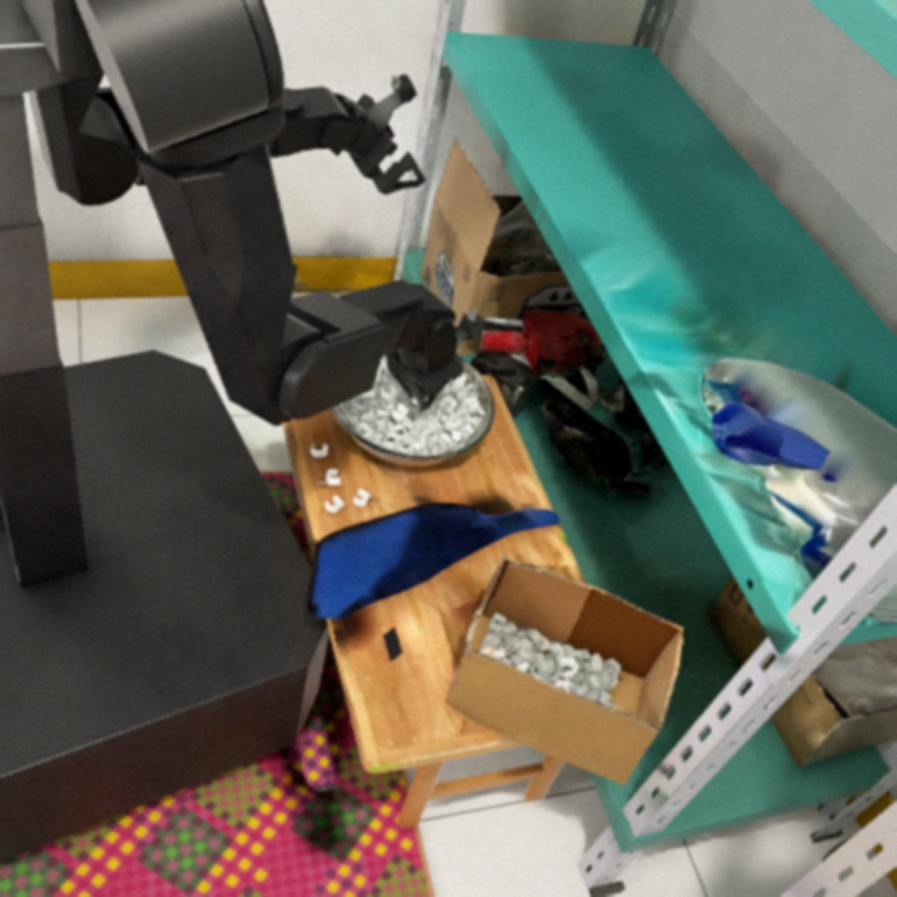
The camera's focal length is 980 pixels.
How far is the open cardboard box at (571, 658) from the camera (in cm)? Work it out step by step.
Physical size ≈ 19.7 cm
Edge pixels: (534, 749), (600, 589)
Apparent size = sqrt((600 - 534)^2 + (749 - 589)^2) = 173 px
Distance = focal length * physical size / apparent size = 980 * 19.7 / 173 = 111.6 cm
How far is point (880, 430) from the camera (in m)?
1.008
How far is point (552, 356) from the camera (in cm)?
158.7
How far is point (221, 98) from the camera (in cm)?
65.5
